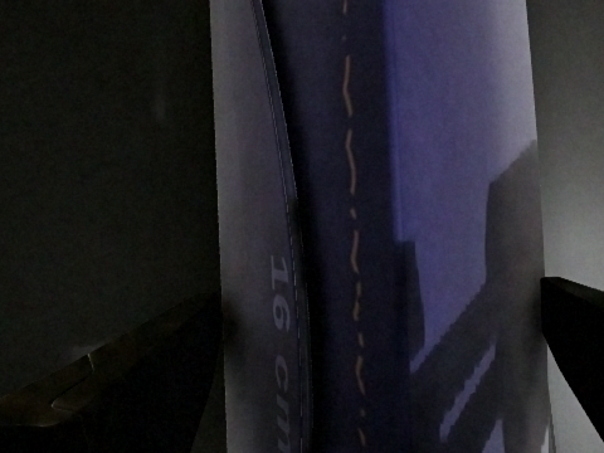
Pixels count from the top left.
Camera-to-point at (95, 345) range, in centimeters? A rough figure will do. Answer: ~15 cm
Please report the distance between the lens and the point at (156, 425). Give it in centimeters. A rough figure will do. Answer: ~8 cm
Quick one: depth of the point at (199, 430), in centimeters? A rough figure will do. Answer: ~15 cm
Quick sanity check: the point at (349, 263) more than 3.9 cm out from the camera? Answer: yep
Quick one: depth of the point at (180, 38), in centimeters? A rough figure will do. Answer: ~15 cm
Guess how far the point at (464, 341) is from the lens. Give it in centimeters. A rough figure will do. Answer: ~7 cm
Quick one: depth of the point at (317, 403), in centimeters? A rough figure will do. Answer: ~7 cm
